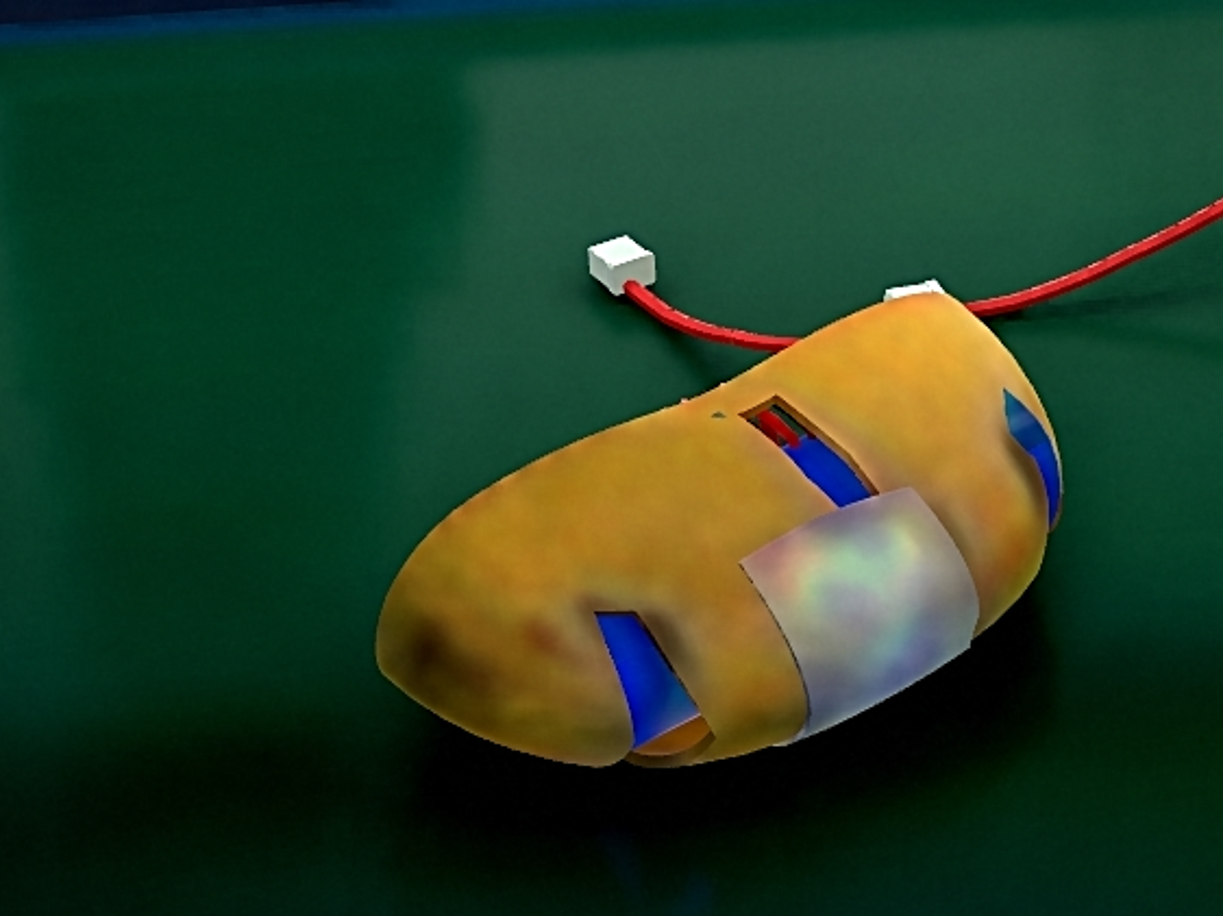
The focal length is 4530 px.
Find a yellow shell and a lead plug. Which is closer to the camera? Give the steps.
Yellow shell: at (619, 586), depth ≈ 47.9 cm
Lead plug: at (625, 251), depth ≈ 58.7 cm
Depths: 47.9 < 58.7
Closer: yellow shell
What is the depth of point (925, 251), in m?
0.597
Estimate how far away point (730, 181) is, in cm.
61.4
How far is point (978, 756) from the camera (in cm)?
49.7
